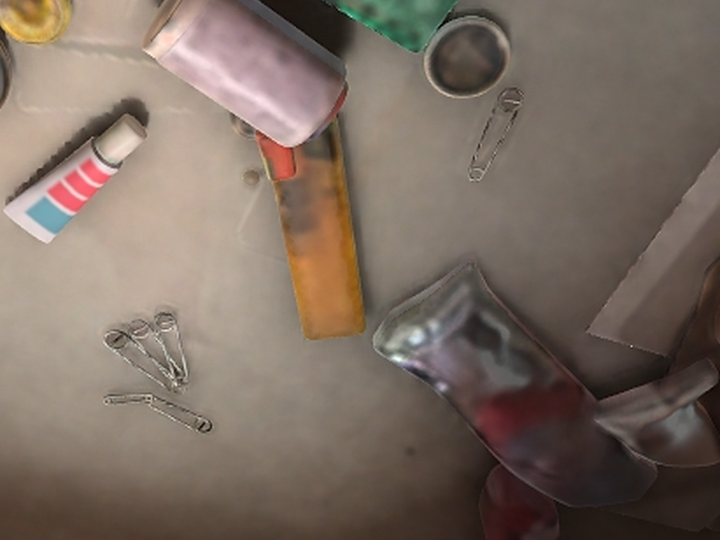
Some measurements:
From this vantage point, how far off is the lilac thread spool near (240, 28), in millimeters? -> 237 mm.
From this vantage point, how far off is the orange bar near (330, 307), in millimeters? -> 307 mm.
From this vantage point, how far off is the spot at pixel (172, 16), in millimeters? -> 231 mm.
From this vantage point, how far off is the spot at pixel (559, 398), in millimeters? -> 335 mm.
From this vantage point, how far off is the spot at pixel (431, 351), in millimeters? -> 319 mm.
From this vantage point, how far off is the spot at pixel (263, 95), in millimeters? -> 245 mm.
